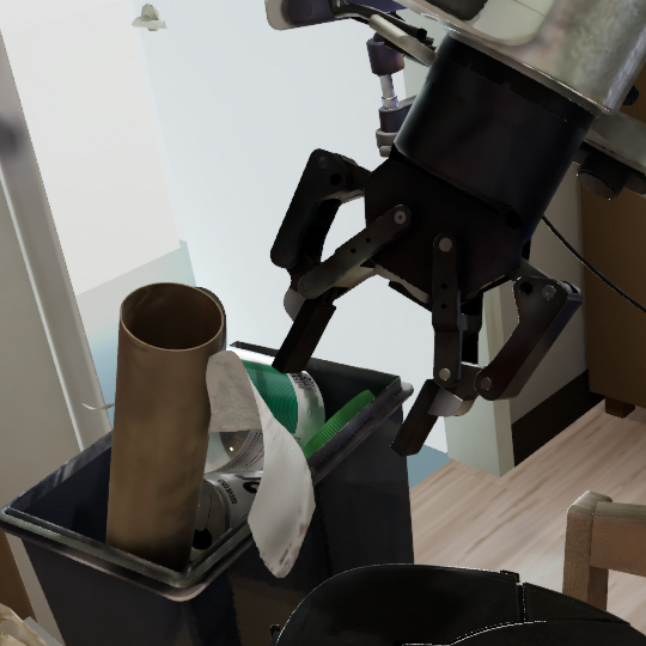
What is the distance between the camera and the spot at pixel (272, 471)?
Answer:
49.7 centimeters
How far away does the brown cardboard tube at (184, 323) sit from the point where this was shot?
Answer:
55.0 centimeters
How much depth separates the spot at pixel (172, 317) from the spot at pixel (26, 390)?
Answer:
111.5 centimeters
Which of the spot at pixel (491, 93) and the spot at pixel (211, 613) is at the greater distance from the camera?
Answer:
The spot at pixel (211, 613)
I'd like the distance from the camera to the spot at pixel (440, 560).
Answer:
232.2 centimeters
